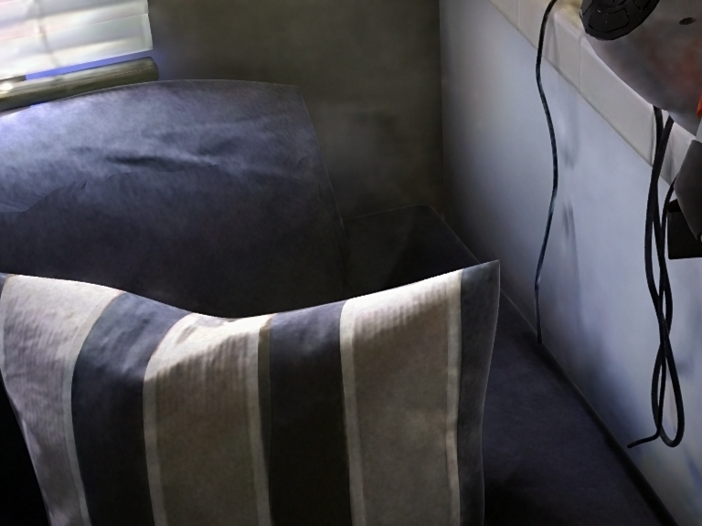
Input: Could you estimate how far the spot at x=164, y=367 is from the camera, in m?
Output: 1.53 m.
Input: Estimate the distance from the camera to the spot at x=34, y=129. Measure in m.
Output: 1.87 m.
Input: Can you estimate how far the spot at x=164, y=367 is from the spot at x=34, y=129, in m?
Output: 0.44 m.
